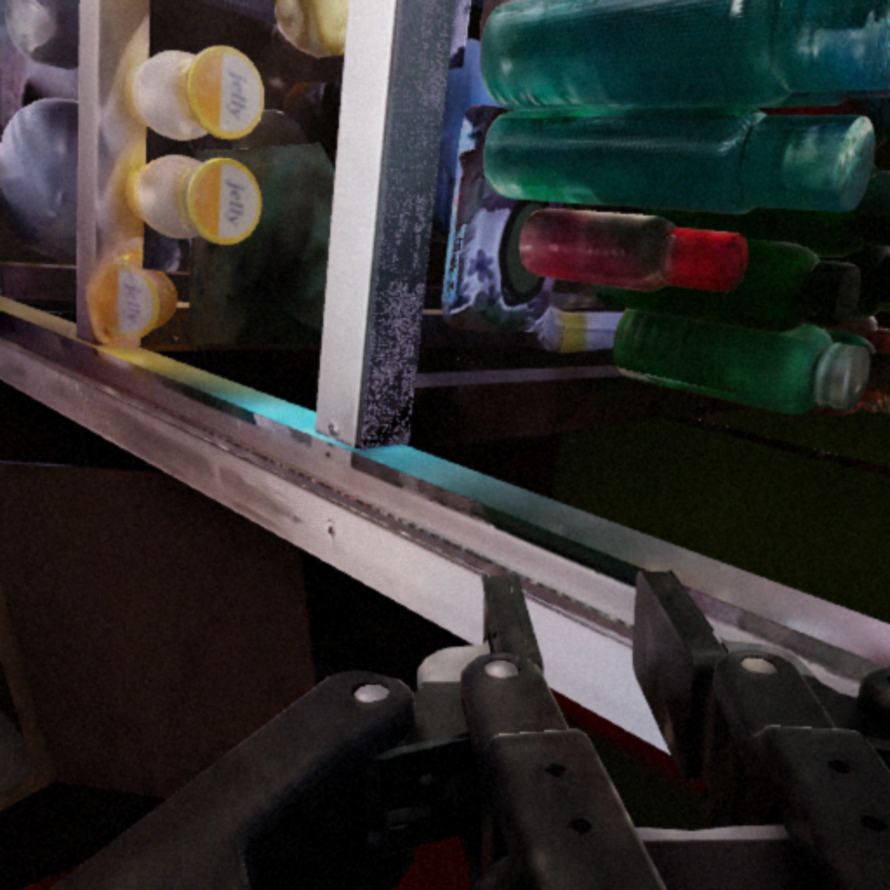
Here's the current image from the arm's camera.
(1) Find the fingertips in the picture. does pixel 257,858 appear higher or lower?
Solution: In the picture, pixel 257,858 appears lower than the fingertips.
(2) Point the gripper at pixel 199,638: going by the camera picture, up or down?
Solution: Down from the camera's view.
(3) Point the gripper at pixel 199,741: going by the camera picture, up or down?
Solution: Down from the camera's view.
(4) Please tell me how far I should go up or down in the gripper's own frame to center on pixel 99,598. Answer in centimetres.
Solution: It's 13.7cm down in the gripper's frame.
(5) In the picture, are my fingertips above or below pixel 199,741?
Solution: The fingertips appear above pixel 199,741 in the picture.
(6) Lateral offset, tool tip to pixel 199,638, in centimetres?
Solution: Best guess: 16.6cm left.
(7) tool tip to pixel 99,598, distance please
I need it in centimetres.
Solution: Estimated at 42.0cm.
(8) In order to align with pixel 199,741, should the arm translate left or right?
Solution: Going by the photo, left.
